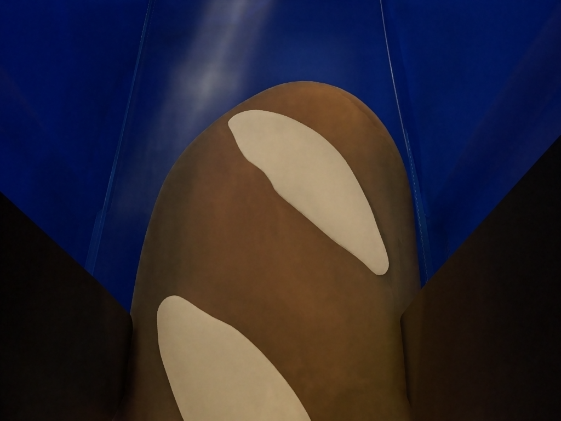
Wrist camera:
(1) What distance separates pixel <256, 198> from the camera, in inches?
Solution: 4.1 inches.
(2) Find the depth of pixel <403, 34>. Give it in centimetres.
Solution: 18.1 centimetres.
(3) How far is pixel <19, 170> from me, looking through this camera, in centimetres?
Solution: 12.4 centimetres.
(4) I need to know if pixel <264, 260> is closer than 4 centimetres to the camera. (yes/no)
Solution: No.
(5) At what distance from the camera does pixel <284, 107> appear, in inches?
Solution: 4.8 inches.
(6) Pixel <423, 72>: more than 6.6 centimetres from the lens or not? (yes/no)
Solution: Yes.
